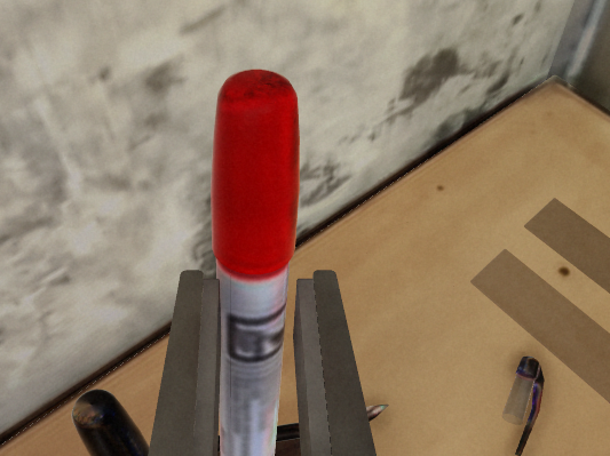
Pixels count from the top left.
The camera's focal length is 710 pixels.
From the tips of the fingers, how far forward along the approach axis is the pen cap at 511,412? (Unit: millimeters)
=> 88 millimeters more.
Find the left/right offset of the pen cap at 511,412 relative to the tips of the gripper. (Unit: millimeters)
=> Best guess: 116 millimeters right.
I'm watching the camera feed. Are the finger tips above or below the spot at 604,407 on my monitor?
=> In the frame, the finger tips are above the spot at 604,407.
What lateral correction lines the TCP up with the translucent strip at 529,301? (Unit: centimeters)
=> That's 13.9 centimeters right.
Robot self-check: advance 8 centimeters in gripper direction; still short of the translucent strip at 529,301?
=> yep
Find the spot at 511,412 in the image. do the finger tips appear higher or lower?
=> The finger tips are higher in the image.
